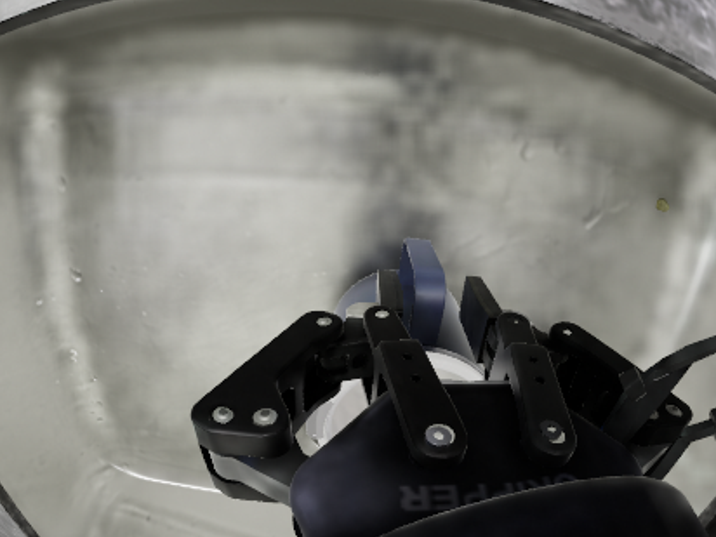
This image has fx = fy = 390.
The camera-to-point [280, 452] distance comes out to 8 cm.
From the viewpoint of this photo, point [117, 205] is 24 cm away.
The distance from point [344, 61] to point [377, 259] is 13 cm.
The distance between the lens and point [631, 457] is 7 cm.
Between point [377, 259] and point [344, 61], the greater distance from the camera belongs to point [377, 259].
